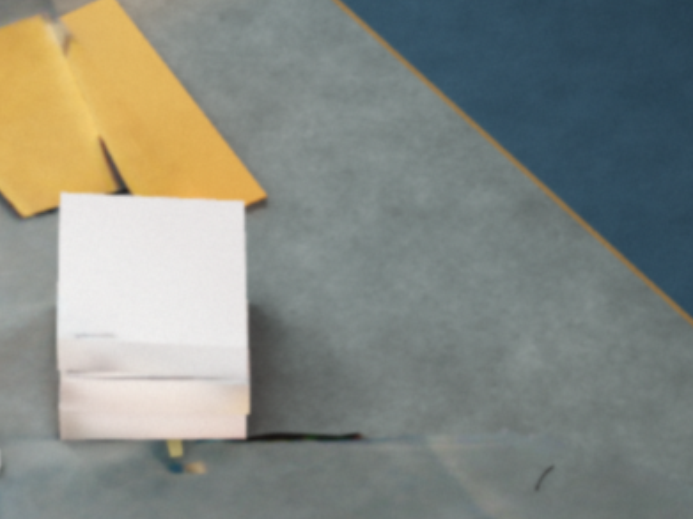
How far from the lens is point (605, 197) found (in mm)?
5724

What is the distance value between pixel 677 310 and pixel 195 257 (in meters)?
0.597

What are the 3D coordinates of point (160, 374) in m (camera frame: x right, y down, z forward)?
(-0.209, 0.129, 4.312)

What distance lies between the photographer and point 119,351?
4.285m

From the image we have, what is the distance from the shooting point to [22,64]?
188.29 inches

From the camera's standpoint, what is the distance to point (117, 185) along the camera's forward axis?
15.251 feet

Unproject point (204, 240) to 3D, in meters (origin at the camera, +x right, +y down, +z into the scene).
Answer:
(-0.161, -0.022, 4.379)

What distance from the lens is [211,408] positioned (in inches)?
170.70

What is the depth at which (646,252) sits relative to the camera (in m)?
5.652

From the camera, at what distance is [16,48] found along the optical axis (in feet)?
15.752

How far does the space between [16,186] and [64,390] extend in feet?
1.353

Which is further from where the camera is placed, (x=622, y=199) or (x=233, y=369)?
(x=622, y=199)

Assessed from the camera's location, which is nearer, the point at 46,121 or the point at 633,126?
the point at 46,121

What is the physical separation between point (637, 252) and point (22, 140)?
1.269m

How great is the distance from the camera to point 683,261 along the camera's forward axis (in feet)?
18.511

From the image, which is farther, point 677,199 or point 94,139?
point 677,199

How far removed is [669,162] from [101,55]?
1.269 metres
